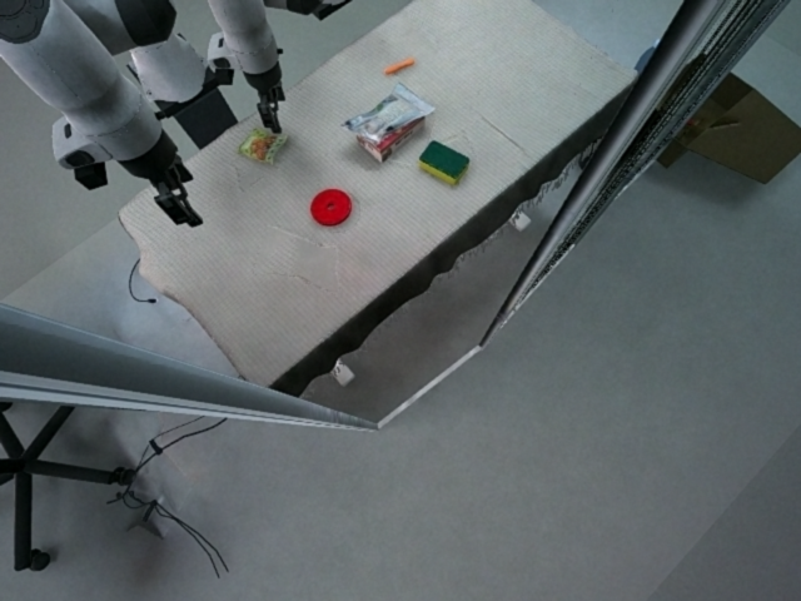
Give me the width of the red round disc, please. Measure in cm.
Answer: 9.8 centimeters.
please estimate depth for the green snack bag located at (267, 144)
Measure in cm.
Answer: 106.3 centimeters.
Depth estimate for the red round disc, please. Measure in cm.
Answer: 99.7 centimeters.
